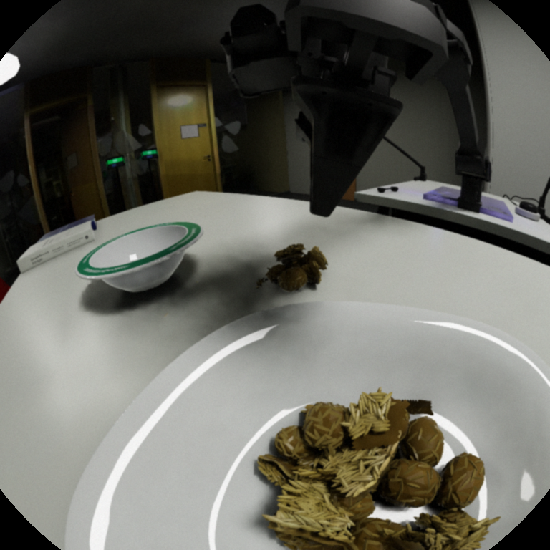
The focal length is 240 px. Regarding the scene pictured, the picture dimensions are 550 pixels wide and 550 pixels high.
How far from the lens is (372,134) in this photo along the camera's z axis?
10.7cm

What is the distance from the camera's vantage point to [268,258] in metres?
0.296

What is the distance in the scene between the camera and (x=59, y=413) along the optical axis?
100 millimetres

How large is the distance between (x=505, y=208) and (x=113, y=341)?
0.875 metres

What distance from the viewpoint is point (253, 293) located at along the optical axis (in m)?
0.229

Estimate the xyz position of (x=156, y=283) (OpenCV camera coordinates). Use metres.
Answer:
(-0.133, 0.010, 0.247)

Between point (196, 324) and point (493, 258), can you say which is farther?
point (493, 258)

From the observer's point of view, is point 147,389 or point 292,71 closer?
point 147,389

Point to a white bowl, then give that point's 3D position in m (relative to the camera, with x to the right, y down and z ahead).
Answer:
(139, 251), at (-0.193, -0.034, 0.304)

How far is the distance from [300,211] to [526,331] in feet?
1.488

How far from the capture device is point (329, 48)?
0.098m

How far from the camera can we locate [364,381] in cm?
11.7

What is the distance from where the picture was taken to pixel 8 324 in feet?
0.612

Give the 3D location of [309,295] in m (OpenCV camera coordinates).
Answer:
(0.032, 0.019, 0.218)

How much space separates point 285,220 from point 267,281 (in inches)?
9.13

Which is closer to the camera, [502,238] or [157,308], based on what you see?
[157,308]

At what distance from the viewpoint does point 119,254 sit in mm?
284

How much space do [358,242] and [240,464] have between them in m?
0.305
